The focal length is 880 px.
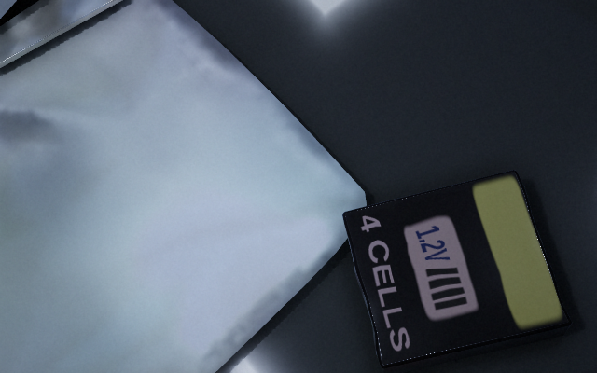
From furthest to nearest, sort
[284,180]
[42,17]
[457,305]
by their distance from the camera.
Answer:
[42,17]
[284,180]
[457,305]

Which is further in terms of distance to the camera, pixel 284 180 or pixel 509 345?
pixel 284 180

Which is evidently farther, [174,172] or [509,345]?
[174,172]

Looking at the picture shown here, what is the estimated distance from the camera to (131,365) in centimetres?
22.0

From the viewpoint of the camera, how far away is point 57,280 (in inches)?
9.05

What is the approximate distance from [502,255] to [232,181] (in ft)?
0.24

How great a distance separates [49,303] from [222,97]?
0.07 metres

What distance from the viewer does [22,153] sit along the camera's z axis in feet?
0.82

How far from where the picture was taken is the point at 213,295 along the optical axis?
22.7 centimetres

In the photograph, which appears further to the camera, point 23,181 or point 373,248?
point 23,181

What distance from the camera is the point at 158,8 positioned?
0.889 ft

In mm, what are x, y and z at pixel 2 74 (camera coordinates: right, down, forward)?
(-90, -34, 267)

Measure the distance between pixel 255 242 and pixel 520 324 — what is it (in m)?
0.07

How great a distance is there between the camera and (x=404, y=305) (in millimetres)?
214

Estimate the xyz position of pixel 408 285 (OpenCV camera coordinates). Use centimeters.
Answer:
(2.7, 2.4, 21.5)

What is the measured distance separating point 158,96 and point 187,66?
13 mm

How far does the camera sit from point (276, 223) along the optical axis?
233 mm

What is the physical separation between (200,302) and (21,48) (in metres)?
0.10

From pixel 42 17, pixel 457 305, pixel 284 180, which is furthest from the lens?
pixel 42 17

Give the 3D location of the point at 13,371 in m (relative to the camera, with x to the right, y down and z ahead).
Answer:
(-0.071, 0.046, 0.219)

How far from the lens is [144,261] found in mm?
231

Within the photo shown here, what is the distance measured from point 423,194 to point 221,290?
0.188 ft

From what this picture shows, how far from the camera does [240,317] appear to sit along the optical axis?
0.23 m
